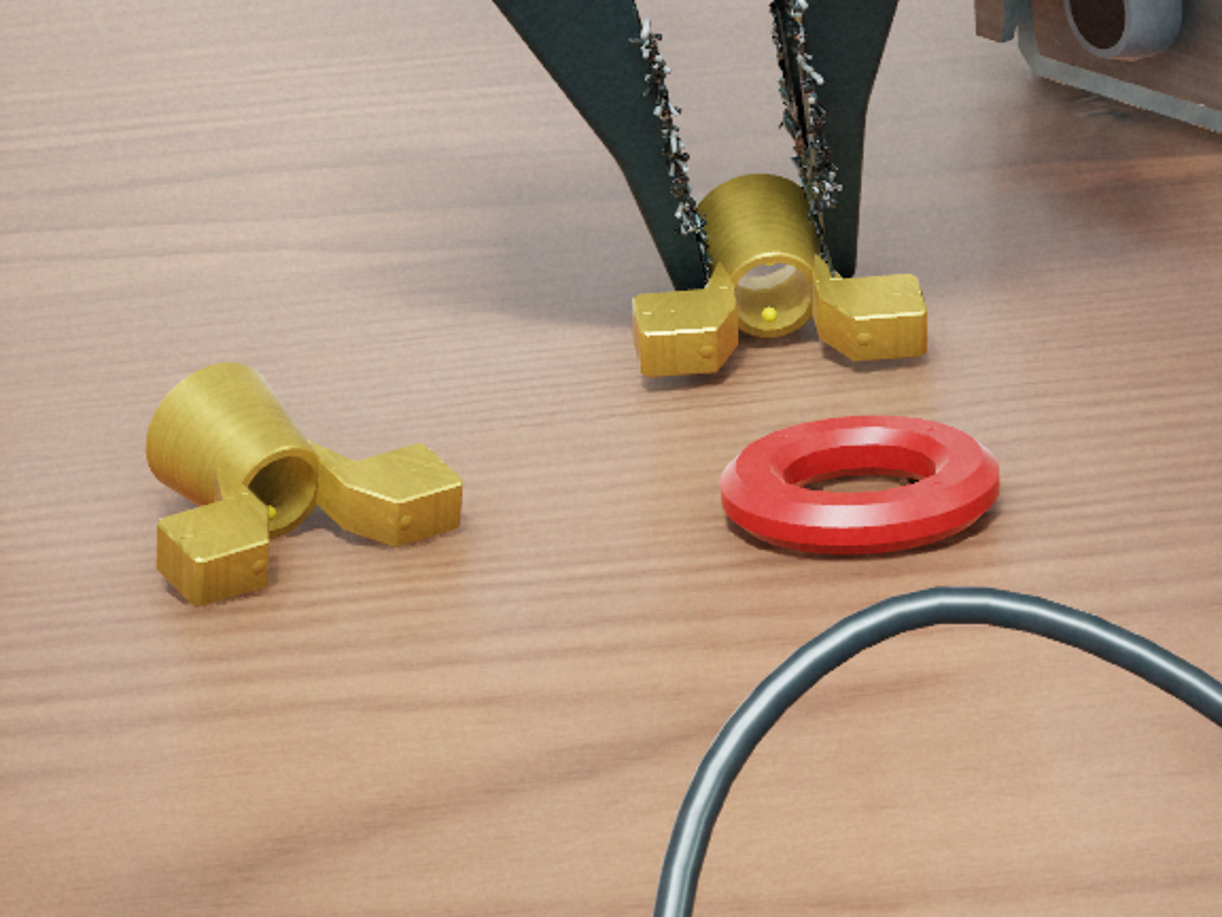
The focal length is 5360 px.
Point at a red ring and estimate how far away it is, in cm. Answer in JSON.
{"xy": [926, 512], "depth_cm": 71.1}
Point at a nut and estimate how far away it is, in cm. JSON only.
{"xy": [665, 323], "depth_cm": 77.3}
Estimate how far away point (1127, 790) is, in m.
0.640
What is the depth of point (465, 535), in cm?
72.8
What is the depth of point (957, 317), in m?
0.800
